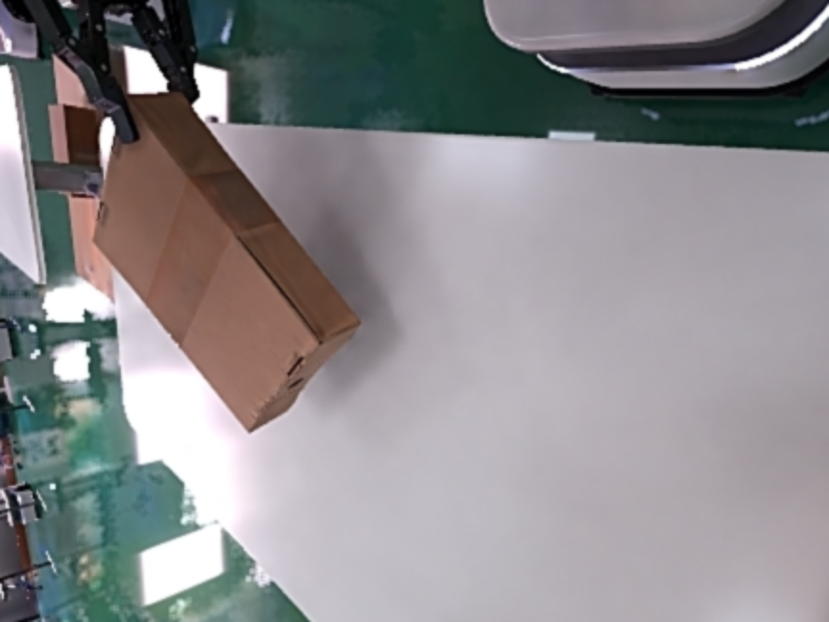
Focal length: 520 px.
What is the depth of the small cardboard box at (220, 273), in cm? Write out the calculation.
Actual size ≈ 25.3 cm
Endpoints: (113, 137), (306, 383)
Size in the image = √((306 - 113)² + (383 - 137)²) = 313 px
Depth = focal length × actual size / size in the image = 520 × 25.3 / 313 = 42.0 cm
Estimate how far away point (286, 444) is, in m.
0.654
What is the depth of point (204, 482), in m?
0.874
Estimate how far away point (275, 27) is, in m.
1.584
